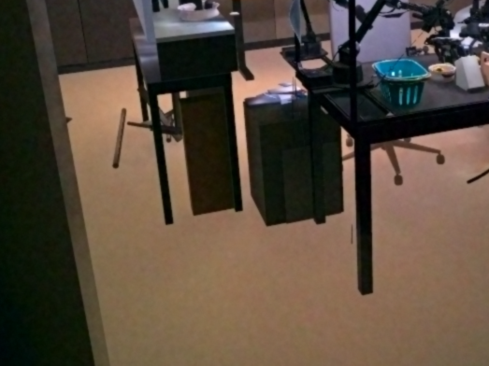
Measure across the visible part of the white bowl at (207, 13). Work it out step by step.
Physical size ~ 18.7 cm
Edges: (180, 12), (217, 10)
Apparent size = sqrt((217 - 180)**2 + (12 - 10)**2) = 37 px
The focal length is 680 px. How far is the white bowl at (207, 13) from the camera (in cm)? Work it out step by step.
Depth = focal length * physical size / apparent size = 680 * 18.7 / 37 = 343.7 cm
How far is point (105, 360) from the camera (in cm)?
203.4
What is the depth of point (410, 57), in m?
3.344
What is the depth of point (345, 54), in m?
2.898
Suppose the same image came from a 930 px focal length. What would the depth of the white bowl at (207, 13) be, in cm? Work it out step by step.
Depth = focal length * physical size / apparent size = 930 * 18.7 / 37 = 470.0 cm
